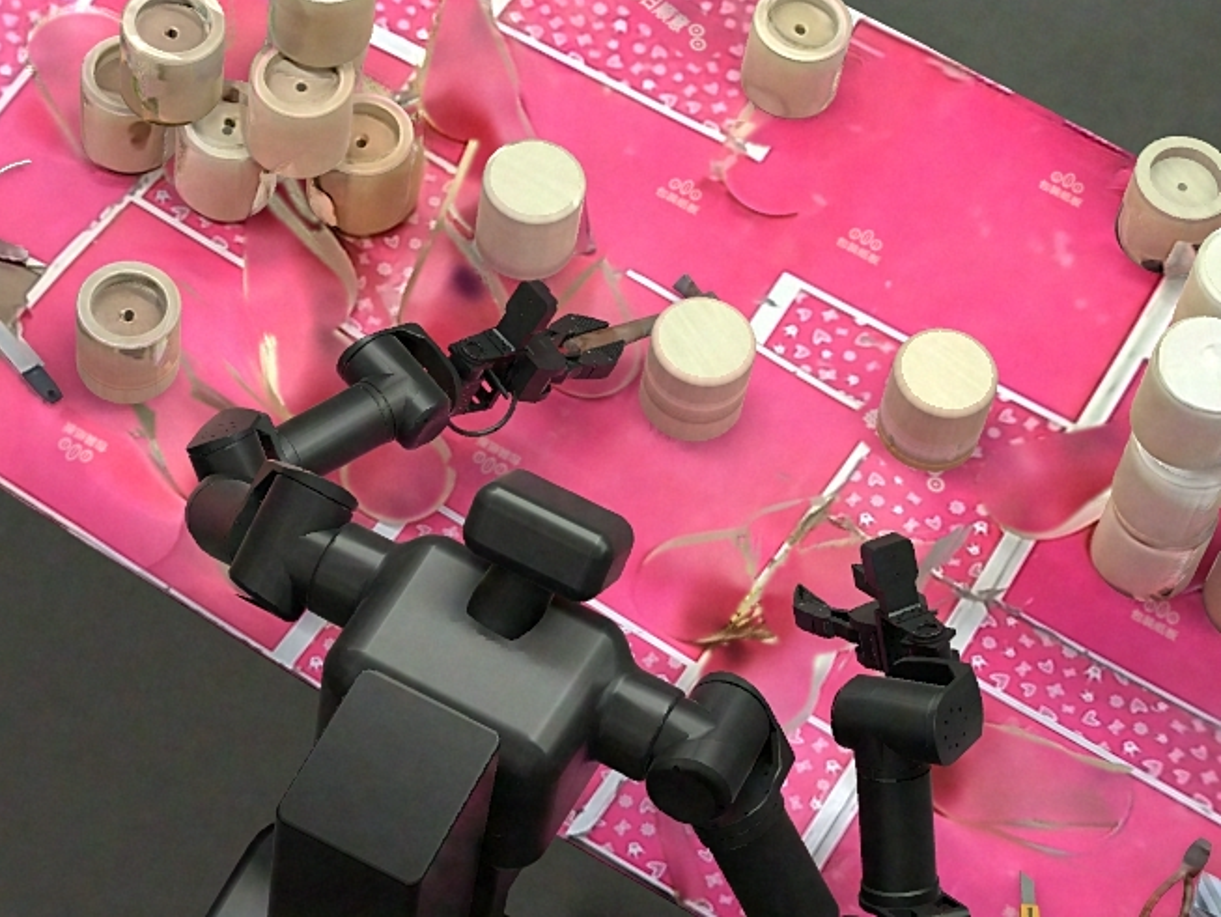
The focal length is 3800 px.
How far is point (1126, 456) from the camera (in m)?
4.33
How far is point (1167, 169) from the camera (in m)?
4.71
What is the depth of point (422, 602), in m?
3.68
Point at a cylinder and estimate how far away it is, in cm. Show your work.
Location: (799, 27)
Opposite edges: (748, 39), (843, 62)
Apparent span = sqrt((843 - 748)**2 + (62 - 39)**2) = 98 px
True span ~ 12.2 cm
Distance from the camera = focal length * true span / apparent span = 3800 * 12.2 / 98 = 473.1 cm
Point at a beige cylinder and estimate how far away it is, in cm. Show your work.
Location: (107, 359)
Opposite edges: (127, 261), (127, 403)
Apparent span = 403 - 261 = 142 px
True span ~ 17.0 cm
Distance from the camera = focal length * true span / apparent span = 3800 * 17.0 / 142 = 454.9 cm
